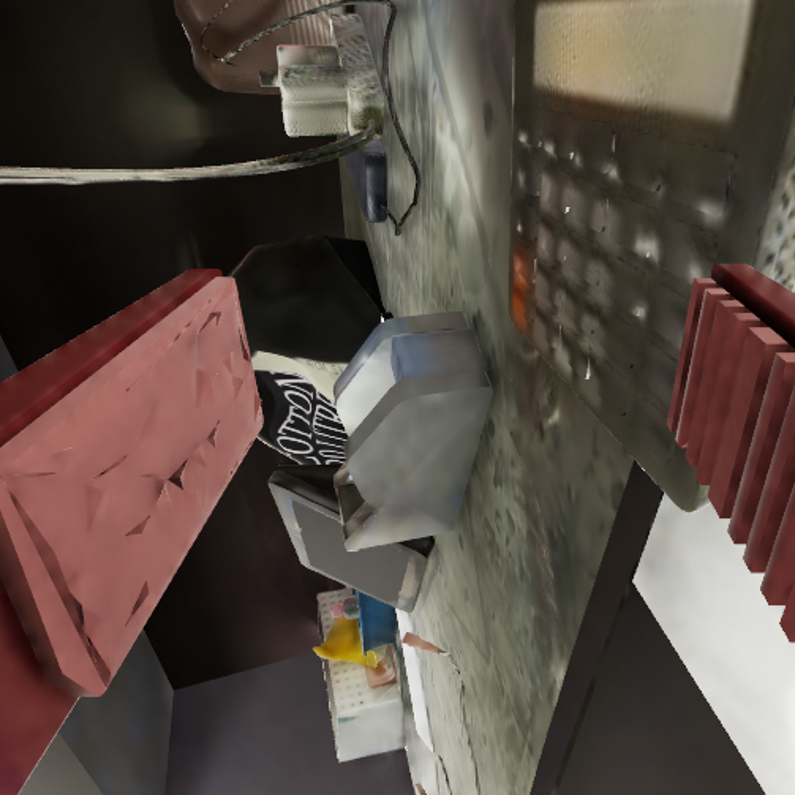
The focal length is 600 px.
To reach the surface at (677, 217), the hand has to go right.
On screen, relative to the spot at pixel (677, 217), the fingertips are lower.
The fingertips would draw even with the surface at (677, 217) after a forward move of 65 millimeters.
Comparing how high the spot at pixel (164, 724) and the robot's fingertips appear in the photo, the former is lower.
